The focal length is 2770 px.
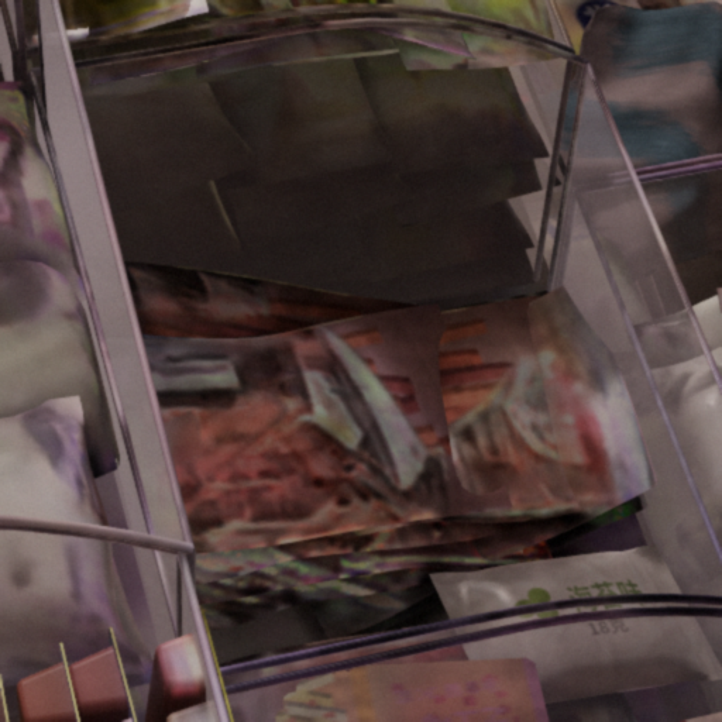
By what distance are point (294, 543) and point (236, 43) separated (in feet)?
0.700

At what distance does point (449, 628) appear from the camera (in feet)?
3.225

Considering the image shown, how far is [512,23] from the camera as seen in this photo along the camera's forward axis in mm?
1237

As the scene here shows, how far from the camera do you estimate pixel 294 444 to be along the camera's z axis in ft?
3.904

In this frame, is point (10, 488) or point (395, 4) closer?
point (10, 488)

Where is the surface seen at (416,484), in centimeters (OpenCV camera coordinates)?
(2.4, 5.3, 119.9)

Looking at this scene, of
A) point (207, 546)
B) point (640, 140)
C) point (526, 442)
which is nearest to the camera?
point (207, 546)

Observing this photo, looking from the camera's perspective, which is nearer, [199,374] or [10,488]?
[10,488]

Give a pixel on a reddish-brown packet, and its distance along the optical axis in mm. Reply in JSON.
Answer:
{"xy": [514, 411], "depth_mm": 1237}

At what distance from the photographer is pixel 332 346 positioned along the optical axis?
122.4 centimetres

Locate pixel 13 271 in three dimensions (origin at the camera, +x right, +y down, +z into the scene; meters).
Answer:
(-0.132, -0.034, 1.056)

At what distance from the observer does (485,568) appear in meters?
1.205

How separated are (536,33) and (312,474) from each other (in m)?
0.227

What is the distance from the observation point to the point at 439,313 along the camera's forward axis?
1257mm

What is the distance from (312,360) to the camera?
121.7cm

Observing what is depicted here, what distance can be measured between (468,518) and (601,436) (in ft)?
0.254

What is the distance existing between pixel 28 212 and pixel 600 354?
308mm

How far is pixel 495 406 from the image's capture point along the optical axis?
1233 mm
